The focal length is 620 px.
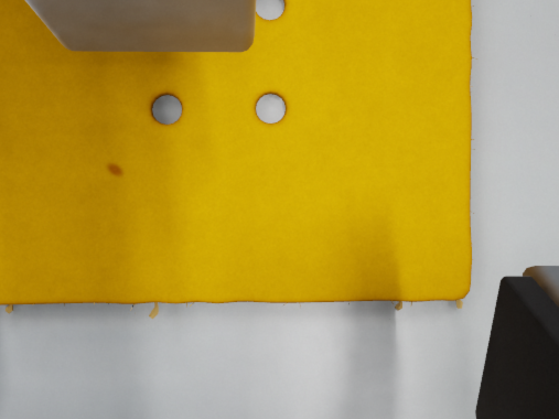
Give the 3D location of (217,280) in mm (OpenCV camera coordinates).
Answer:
(-12, 14, 117)

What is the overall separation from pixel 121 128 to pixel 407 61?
5.7 cm

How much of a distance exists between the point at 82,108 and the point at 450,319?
8.3 cm

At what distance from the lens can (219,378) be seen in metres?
0.12

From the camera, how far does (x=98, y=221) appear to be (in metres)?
0.12

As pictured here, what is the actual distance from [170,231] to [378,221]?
0.04 metres

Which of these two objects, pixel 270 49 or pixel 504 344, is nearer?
pixel 504 344

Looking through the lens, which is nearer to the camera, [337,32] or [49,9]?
[49,9]

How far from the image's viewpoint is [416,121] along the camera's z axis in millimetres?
121

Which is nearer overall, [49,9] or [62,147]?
[49,9]

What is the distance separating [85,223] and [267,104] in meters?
0.04

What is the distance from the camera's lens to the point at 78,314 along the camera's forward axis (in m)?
0.12

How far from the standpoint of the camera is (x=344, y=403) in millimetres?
122

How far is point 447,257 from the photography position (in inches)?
4.72

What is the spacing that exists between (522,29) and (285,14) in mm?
47

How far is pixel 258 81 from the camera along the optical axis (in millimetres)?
120

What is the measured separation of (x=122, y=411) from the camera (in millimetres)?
119

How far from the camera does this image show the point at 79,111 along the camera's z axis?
0.12 m

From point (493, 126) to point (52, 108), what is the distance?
8.7 centimetres

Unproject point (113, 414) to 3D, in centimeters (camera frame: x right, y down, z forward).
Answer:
(-3.3, 4.0, 11.9)

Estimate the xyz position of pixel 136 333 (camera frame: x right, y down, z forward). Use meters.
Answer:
(-0.028, 0.024, 0.120)
